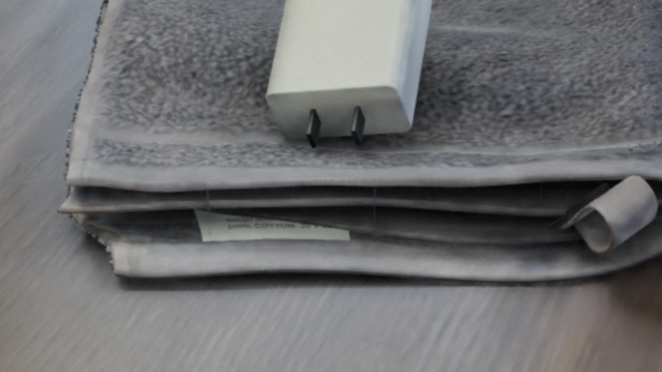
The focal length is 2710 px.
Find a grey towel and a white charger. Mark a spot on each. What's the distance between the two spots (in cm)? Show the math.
Grey towel: at (566, 119), depth ≈ 75.1 cm
White charger: at (358, 23), depth ≈ 73.8 cm
Difference across the image ≈ 6.3 cm
Depth difference = 75.1 - 73.8 = 1.3 cm
Distance = √(difference across the image² + depth difference²) = √(6.3² + 1.3²) = 6.4 cm
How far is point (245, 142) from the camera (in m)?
0.74
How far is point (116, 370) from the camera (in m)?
0.67
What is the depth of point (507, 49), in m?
0.78
